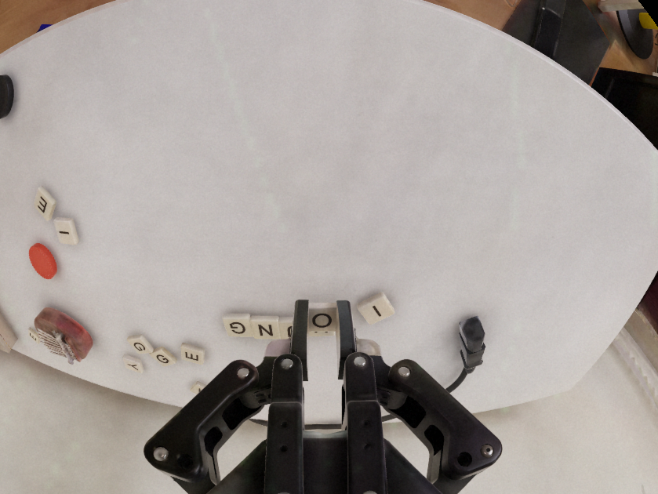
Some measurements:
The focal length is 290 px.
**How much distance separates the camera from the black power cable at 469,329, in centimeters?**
Approx. 18.6 centimeters.

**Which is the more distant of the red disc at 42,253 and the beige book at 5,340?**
The beige book.

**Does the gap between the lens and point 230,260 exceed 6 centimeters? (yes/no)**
Yes.

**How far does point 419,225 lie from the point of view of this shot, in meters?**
Approx. 0.155 meters.

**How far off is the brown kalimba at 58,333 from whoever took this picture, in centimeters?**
Approx. 16.1 centimeters.

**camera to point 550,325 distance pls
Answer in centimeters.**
Approx. 21.4 centimeters.

